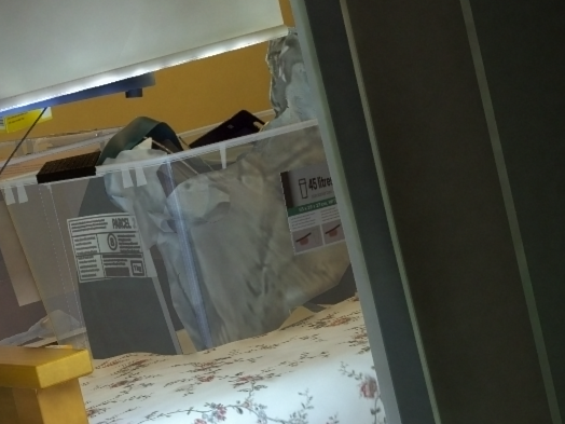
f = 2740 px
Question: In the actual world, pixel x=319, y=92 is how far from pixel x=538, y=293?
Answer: approximately 0.31 metres

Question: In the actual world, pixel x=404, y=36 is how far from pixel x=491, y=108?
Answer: approximately 0.12 metres

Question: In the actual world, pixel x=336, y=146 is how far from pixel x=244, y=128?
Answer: approximately 1.07 metres

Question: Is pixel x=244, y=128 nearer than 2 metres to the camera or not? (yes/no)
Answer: no

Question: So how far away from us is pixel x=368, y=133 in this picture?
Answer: approximately 2.77 metres

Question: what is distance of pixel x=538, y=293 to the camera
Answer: approximately 2.83 metres

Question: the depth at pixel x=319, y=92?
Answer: approximately 2.76 metres

